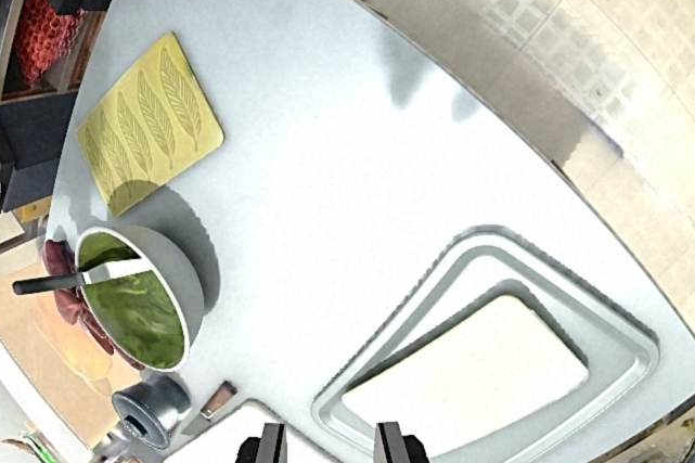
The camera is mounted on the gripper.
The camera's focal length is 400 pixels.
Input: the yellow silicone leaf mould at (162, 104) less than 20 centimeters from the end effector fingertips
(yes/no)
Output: no
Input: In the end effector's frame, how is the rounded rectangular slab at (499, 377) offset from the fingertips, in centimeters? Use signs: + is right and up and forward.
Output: [14.4, -9.1, 15.9]
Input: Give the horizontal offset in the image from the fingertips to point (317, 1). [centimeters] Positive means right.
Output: -0.6
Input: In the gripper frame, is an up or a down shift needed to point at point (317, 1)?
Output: up
